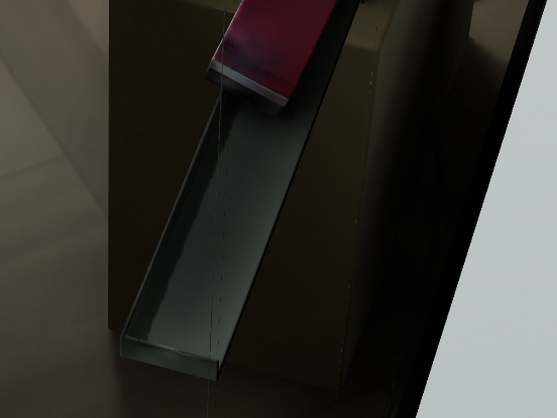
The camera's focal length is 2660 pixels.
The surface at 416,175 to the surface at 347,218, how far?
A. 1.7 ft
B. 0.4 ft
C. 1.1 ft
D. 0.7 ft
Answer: C
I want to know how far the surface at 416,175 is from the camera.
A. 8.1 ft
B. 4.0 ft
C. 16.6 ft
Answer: A
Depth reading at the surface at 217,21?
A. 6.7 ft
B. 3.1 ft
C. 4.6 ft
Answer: A
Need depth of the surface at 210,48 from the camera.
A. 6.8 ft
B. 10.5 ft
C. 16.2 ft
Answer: A
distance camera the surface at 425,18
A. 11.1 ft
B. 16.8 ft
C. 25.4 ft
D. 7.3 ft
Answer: D
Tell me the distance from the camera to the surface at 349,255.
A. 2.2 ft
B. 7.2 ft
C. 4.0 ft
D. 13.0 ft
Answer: B
